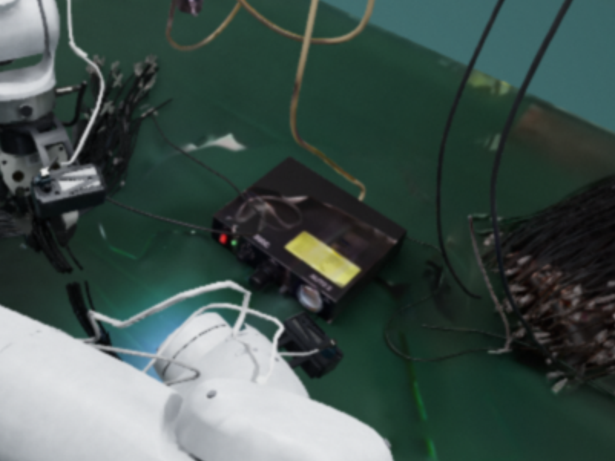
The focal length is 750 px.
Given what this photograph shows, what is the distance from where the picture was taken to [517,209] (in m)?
1.350

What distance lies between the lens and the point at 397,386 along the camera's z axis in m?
1.075

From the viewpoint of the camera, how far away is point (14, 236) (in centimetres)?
114.9

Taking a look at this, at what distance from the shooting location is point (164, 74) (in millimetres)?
1478

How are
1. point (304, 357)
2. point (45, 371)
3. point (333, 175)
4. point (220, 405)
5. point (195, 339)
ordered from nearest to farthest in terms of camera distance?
point (220, 405)
point (45, 371)
point (195, 339)
point (304, 357)
point (333, 175)

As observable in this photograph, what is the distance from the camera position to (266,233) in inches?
45.38

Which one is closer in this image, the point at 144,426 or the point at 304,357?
the point at 144,426

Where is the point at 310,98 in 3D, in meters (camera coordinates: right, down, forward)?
(0.006, -0.262, 1.485)

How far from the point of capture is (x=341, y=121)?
4.754ft

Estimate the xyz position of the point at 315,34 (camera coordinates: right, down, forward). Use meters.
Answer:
(0.016, -0.431, 1.639)

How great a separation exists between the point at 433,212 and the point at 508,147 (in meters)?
0.254

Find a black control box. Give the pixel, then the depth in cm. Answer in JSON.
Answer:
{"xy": [307, 242], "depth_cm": 115.3}

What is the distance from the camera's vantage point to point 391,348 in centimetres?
111.6

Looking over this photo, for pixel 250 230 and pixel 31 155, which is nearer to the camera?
pixel 31 155

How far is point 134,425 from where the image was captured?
0.328 metres

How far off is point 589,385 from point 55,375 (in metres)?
0.947

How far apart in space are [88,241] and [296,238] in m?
0.330

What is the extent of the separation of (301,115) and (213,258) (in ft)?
1.307
